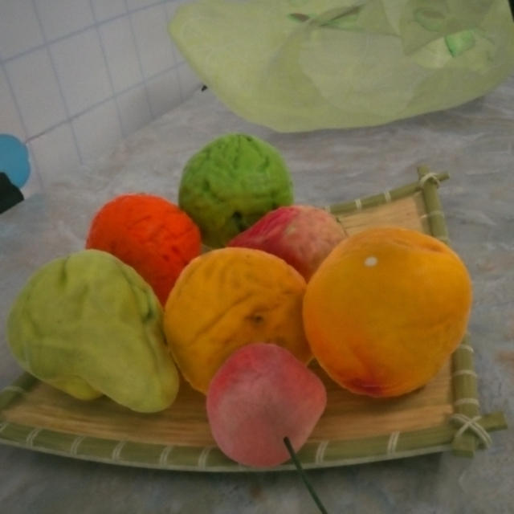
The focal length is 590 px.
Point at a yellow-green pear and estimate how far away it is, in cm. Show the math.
Location: (56, 328)
Opposite edges: (71, 395), (134, 270)
Size in pixels = √((134 - 71)² + (395 - 270)²) = 140 px
Actual size ≈ 6.0 cm
Distance from the camera = focal length · actual size / size in pixels = 590 · 6.0 / 140 = 25.3 cm
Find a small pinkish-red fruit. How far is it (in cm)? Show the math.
Location: (254, 386)
Opposite edges: (258, 466), (314, 374)
Size in pixels = √((314 - 258)² + (466 - 374)²) = 108 px
Actual size ≈ 3.8 cm
Distance from the camera = focal length · actual size / size in pixels = 590 · 3.8 / 108 = 20.8 cm
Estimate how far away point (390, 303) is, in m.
0.21
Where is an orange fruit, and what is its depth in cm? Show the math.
Location: (398, 325)
Opposite edges: (333, 379), (438, 240)
Size in pixels = √((438 - 333)² + (379 - 240)²) = 174 px
Actual size ≈ 6.7 cm
Distance from the camera = focal length · actual size / size in pixels = 590 · 6.7 / 174 = 22.7 cm
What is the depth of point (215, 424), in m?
0.21
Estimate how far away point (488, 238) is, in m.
0.36
